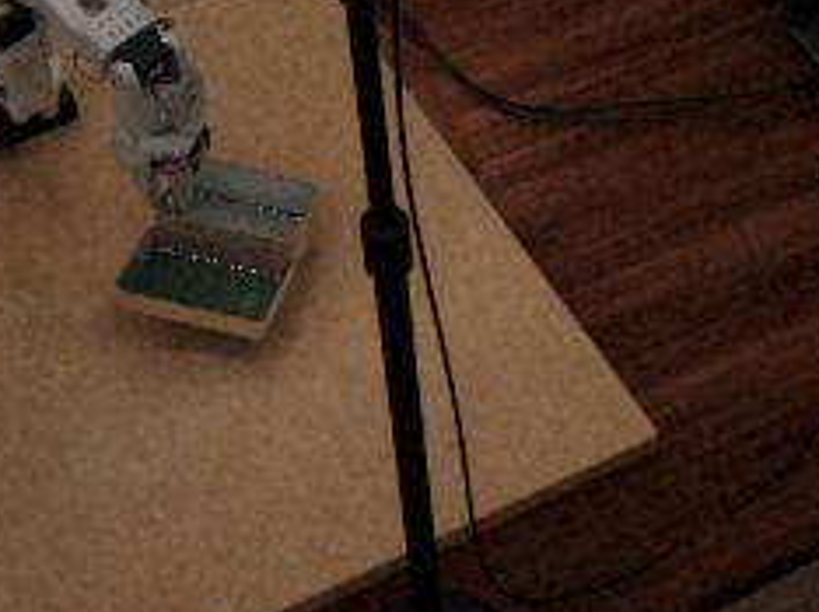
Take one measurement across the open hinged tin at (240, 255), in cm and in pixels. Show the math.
Real span ~ 11.7 cm
Edge pixels: (157, 214), (289, 280)
Span in the image = sqrt((289 - 157)**2 + (280 - 214)**2) = 148 px
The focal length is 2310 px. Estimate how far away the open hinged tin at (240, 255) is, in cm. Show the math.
Distance = focal length * real span / span in the image = 2310 * 11.7 / 148 = 182.6 cm
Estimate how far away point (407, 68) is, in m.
1.970
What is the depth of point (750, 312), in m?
1.793
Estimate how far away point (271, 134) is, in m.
1.886
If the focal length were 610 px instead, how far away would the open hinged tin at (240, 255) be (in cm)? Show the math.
Distance = focal length * real span / span in the image = 610 * 11.7 / 148 = 48.2 cm
